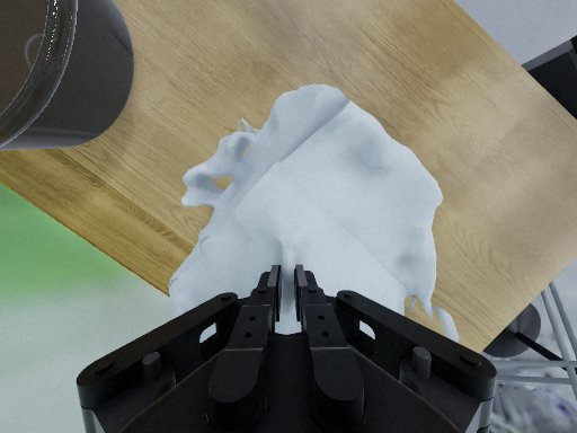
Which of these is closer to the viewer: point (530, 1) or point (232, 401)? point (232, 401)
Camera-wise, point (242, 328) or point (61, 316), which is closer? point (242, 328)
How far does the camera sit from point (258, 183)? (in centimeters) 16.2
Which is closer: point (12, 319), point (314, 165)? point (314, 165)
